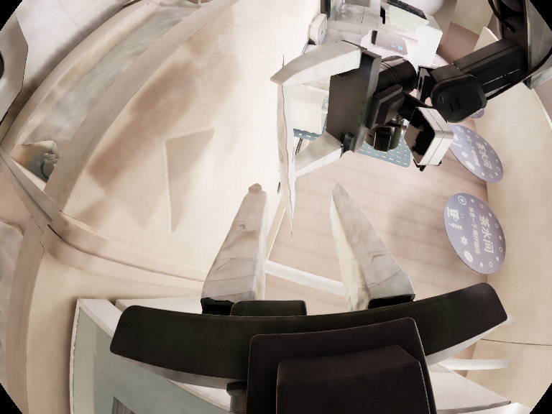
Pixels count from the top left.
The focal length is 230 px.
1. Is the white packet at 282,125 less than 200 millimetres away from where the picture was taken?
Yes
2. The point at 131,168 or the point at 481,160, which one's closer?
The point at 131,168
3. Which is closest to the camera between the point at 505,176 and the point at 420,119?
The point at 420,119
